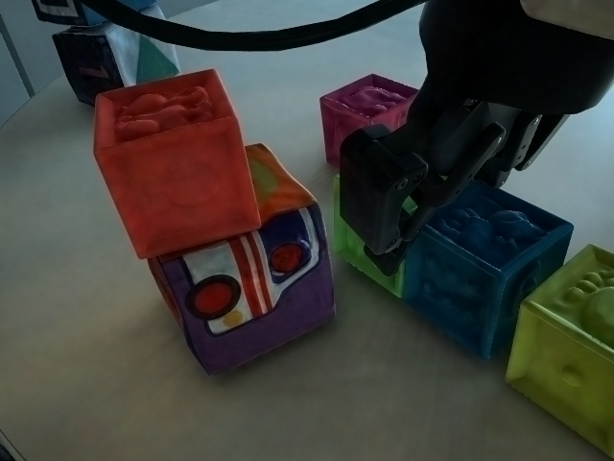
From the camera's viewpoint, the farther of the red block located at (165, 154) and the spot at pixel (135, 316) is the spot at pixel (135, 316).
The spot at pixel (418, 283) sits 28.8 cm from the camera.
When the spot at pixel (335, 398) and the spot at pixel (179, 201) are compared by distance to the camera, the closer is the spot at pixel (179, 201).
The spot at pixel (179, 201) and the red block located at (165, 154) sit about 2.1 cm from each other.
